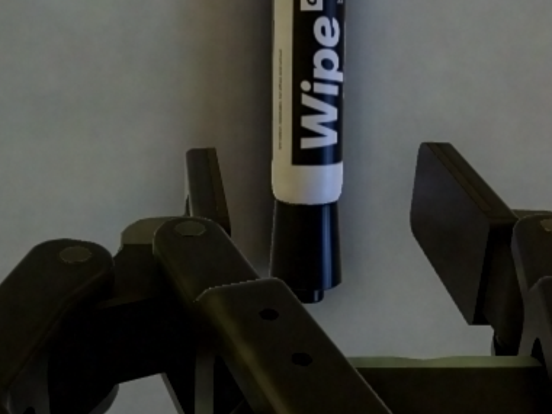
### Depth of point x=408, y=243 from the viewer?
Approx. 23.1 cm

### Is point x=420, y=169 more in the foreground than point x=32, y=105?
Yes

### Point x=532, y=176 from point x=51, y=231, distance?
Approx. 13.6 cm

